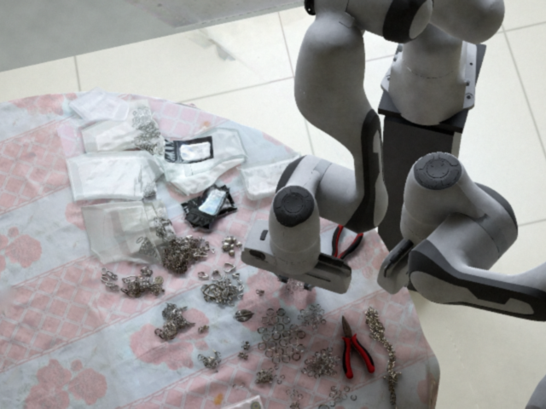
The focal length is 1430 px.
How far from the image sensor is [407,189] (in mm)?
2089

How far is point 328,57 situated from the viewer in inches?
85.97

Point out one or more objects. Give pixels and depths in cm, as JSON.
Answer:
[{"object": "pouch", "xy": [210, 195], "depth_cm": 271.9}, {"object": "jump ring chain", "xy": [373, 320], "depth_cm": 259.1}, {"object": "large cloudy bag", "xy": [127, 225], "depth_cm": 267.0}]

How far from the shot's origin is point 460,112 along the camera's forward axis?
2.781 metres

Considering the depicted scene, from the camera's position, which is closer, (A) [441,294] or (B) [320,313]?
(A) [441,294]

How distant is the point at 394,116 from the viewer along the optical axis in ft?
9.186

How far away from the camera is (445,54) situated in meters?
2.602

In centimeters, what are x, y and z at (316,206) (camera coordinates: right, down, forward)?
(7.3, 0.4, 237.8)

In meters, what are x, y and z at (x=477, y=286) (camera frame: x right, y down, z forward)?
(0.282, 0.114, 1.972)

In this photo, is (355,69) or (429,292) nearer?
(429,292)

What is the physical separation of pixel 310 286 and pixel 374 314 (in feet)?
0.416

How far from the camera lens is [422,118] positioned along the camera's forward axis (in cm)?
276.3

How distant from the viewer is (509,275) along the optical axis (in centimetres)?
195.0

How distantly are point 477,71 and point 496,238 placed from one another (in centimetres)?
84.2

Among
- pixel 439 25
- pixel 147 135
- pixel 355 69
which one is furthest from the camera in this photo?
pixel 147 135

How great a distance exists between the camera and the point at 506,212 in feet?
6.759

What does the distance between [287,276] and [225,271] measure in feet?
0.458

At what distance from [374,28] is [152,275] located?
2.347ft
